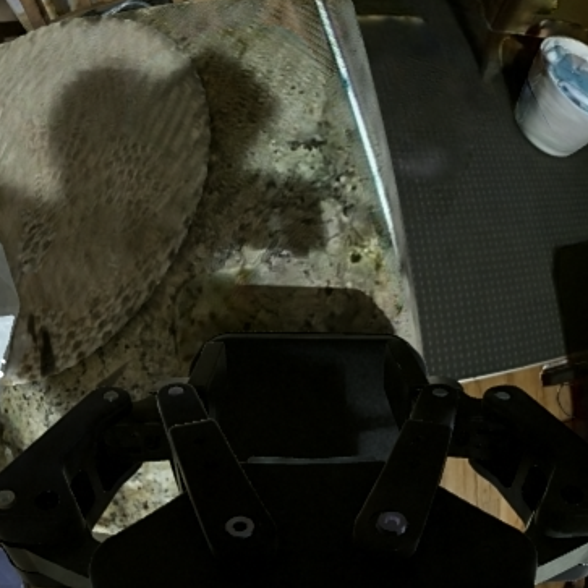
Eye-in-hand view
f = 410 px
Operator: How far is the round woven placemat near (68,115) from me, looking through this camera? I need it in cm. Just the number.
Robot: 29.7
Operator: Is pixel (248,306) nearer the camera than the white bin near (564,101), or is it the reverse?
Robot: pixel (248,306)
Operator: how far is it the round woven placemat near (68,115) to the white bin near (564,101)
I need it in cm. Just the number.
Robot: 146.5
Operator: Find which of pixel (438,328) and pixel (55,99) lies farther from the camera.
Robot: pixel (438,328)
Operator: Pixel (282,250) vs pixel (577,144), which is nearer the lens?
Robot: pixel (282,250)
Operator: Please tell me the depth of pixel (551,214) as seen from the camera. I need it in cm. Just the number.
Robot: 131.1
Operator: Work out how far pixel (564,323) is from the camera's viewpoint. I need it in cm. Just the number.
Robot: 123.4
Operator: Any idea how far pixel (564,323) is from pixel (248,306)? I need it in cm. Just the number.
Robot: 138.9
